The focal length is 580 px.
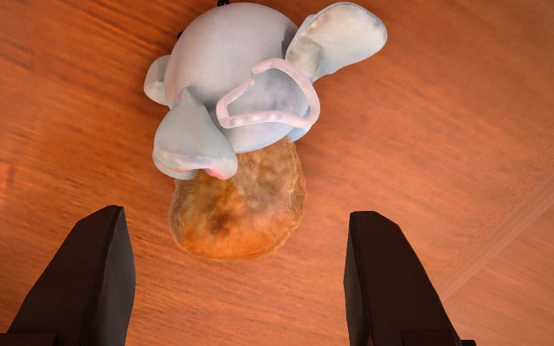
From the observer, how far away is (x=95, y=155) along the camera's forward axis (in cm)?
19.3

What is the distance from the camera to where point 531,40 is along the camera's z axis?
0.169m

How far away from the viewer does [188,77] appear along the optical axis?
0.443 ft

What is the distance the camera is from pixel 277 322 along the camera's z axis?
0.246m

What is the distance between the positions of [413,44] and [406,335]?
9.2 cm

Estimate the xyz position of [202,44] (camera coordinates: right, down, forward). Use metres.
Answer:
(-0.017, -0.029, 0.134)

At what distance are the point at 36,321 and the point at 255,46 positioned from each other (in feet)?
0.246

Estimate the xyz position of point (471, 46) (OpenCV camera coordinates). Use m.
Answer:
(0.056, -0.037, 0.170)

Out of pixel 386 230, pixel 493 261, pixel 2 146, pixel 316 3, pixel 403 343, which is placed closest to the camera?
pixel 403 343

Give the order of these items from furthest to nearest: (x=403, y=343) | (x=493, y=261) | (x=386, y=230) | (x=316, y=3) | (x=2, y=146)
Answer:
(x=493, y=261) > (x=2, y=146) > (x=316, y=3) > (x=386, y=230) > (x=403, y=343)

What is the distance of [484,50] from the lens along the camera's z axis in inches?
6.71

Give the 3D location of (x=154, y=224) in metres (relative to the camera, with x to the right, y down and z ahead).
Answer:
(-0.044, 0.019, 0.212)

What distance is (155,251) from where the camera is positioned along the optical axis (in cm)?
22.0

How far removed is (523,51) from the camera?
171 mm

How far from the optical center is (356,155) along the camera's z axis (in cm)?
19.3

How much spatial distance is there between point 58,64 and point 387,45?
3.81 inches

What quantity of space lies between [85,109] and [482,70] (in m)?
0.122

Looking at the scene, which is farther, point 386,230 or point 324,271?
point 324,271

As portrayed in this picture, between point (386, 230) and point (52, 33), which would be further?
point (52, 33)

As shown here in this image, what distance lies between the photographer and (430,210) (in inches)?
8.19

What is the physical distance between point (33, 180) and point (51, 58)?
49mm

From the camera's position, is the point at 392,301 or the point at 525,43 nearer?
the point at 392,301
